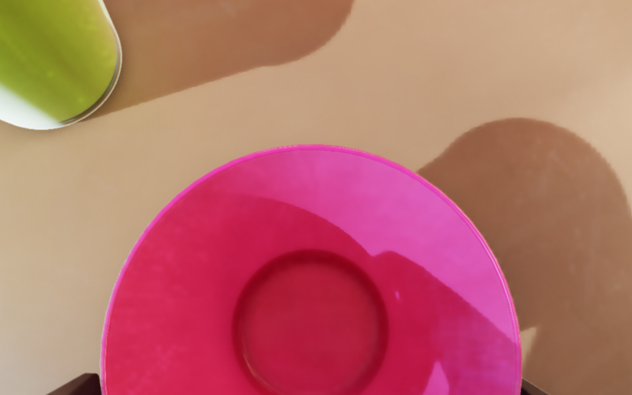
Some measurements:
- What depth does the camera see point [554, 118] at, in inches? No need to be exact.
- 7 in.
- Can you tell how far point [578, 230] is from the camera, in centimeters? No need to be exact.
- 18 cm.
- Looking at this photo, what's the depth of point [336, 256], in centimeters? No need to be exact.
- 17 cm.
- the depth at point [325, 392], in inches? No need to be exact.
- 6 in.
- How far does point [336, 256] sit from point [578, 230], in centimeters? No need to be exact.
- 9 cm.
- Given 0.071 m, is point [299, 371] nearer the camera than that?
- No.
